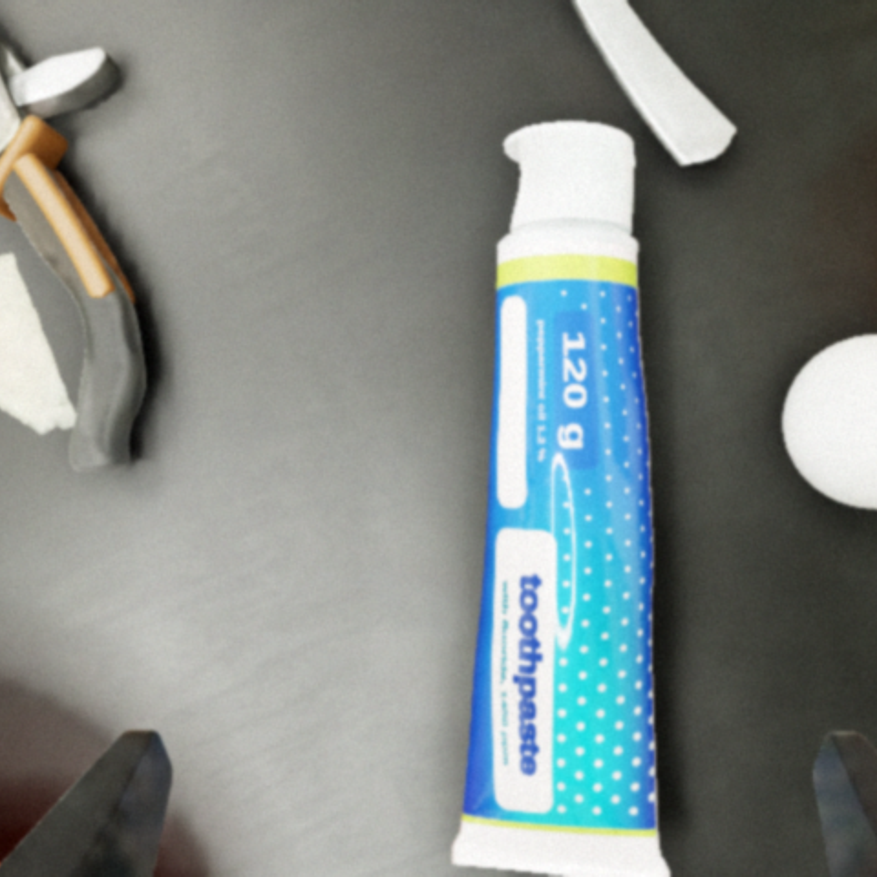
(1) Could you work out how far sideways the hand needs to shift to line up with the fork located at (645, 59)?
[A] right: 3.7 centimeters [B] left: 3.7 centimeters
Solution: A
(2) Is the target, the toothpaste tube located at (560, 596), left or right of where the fingers are?
[A] left [B] right
Solution: B
(3) How far across, left or right, is the spot at pixel (552, 53) from the jaws? I need it in cm.
Solution: Right: 1.4 centimeters.
